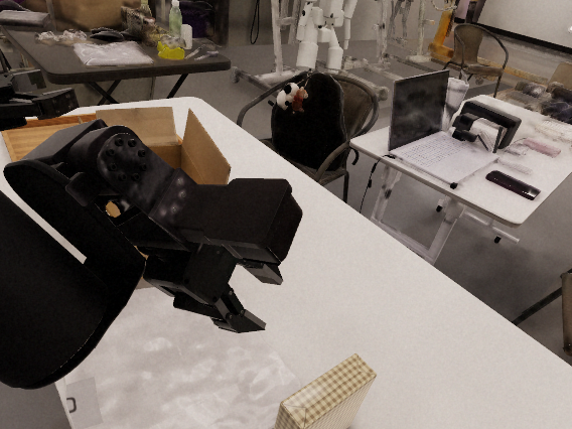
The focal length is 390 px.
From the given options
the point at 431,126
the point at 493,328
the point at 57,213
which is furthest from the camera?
the point at 431,126

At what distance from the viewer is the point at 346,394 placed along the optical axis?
0.36 m

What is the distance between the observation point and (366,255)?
69.8 centimetres

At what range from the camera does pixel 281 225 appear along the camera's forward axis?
0.751ft

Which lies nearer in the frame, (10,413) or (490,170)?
(10,413)

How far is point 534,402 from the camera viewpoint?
0.50 metres

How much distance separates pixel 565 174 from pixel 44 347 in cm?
166.0

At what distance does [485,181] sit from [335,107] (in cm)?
63.6

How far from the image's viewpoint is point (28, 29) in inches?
67.15

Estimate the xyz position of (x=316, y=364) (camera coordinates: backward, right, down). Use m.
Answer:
(-0.499, 0.040, 0.193)

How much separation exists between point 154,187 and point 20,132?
30.96 inches

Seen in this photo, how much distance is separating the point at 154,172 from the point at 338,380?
10.14 inches

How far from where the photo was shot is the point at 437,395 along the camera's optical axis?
1.607 feet

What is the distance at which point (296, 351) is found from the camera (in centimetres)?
50.9

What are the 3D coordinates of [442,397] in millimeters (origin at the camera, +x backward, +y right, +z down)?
(-489, 197, 231)

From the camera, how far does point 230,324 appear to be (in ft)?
1.16

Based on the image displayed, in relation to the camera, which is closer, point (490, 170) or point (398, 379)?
point (398, 379)
